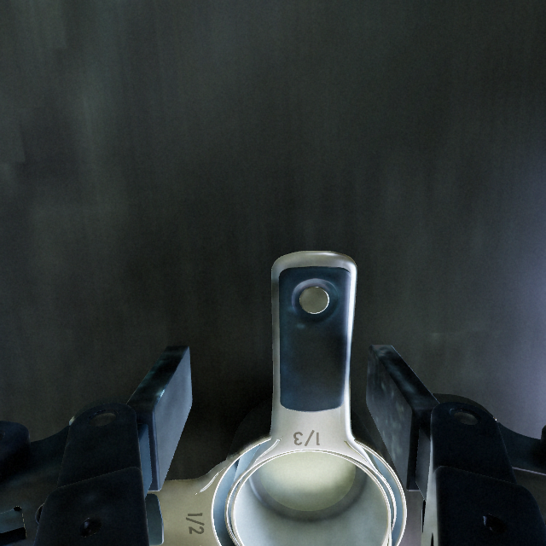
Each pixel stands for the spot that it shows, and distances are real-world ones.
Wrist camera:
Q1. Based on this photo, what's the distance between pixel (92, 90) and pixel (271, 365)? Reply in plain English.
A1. About 5.2 in apart.

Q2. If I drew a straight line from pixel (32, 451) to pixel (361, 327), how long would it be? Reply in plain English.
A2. Close to 4.7 in.

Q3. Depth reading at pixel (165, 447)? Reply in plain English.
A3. 3.4 in or so.

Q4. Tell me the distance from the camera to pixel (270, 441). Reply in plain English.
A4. Depth: 4.8 in.

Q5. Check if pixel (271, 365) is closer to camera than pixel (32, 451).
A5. no

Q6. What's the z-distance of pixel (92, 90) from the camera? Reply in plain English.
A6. I'd estimate 5.2 in.

